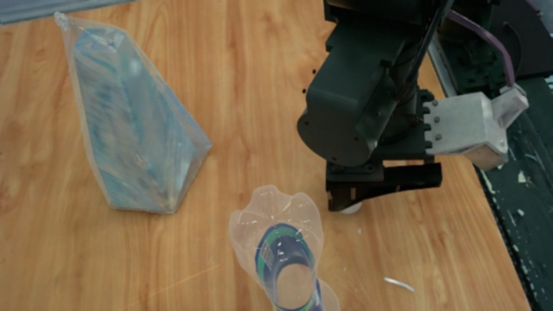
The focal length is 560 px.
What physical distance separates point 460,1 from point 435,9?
0.35 meters

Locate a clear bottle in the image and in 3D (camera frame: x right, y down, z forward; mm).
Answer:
[269,227], at (-5, 45, 351)

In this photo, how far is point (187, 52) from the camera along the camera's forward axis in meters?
0.81

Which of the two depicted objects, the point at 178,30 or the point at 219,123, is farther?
the point at 178,30

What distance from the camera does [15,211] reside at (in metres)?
0.67

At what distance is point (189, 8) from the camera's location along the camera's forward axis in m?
0.88

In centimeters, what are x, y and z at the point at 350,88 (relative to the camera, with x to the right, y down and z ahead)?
(4.9, -4.4, 37.0)

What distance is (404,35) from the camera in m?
0.39

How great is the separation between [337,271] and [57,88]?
48.8 centimetres

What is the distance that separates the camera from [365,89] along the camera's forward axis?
36.9 centimetres

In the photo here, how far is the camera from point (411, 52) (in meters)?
0.42

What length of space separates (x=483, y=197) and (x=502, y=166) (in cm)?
4.7

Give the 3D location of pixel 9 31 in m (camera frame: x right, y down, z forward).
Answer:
(-0.429, -0.199, 0.902)

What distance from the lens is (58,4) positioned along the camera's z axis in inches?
38.92

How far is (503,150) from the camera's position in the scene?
0.48m

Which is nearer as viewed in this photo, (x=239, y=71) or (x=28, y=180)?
(x=28, y=180)

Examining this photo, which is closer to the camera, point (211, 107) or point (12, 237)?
point (12, 237)

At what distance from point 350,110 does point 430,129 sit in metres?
0.17
